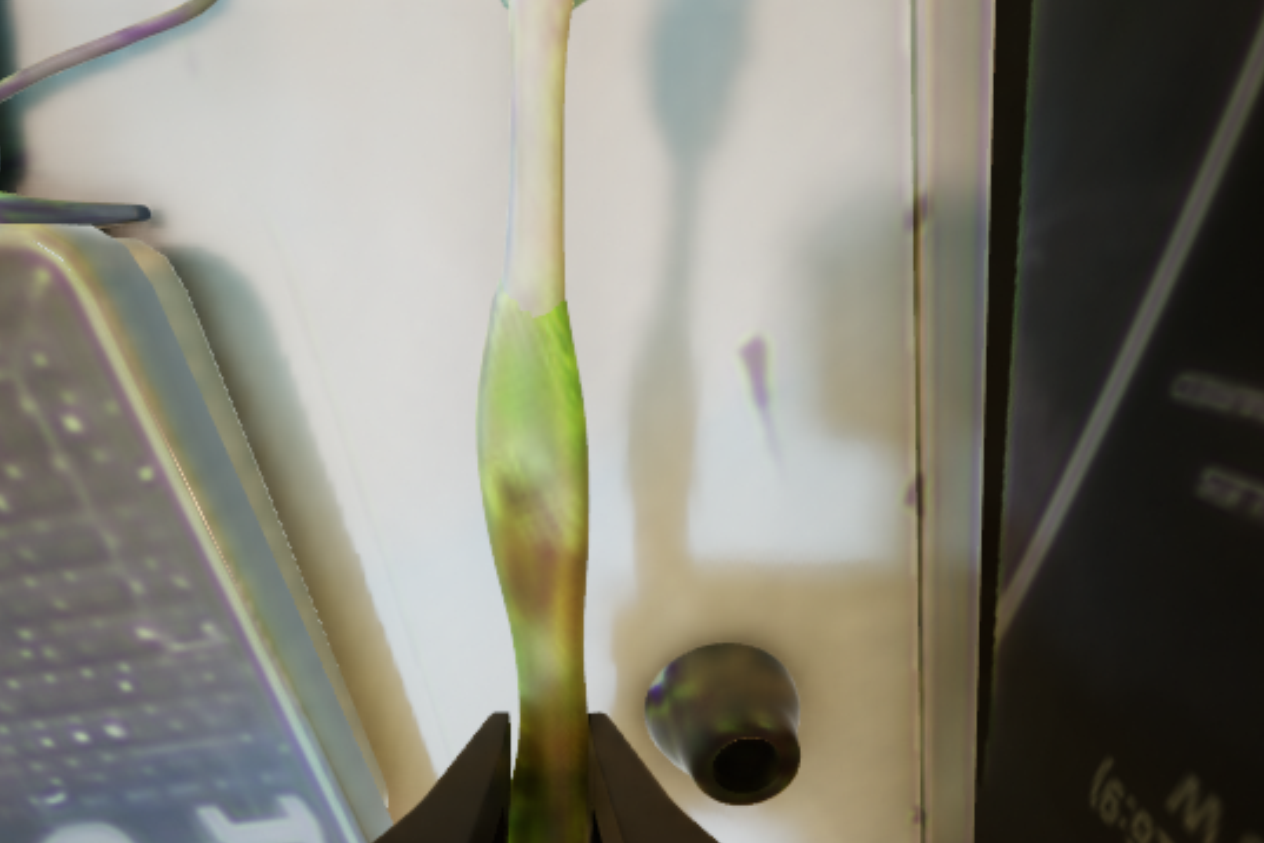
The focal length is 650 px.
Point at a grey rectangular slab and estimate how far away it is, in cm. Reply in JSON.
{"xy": [83, 592], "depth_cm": 12.3}
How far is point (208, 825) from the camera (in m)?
0.15
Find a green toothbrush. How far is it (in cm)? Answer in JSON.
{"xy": [549, 634], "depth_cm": 9.2}
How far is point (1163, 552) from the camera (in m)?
0.19
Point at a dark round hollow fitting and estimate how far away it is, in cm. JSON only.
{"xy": [695, 719], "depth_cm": 15.3}
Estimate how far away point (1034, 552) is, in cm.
24.7
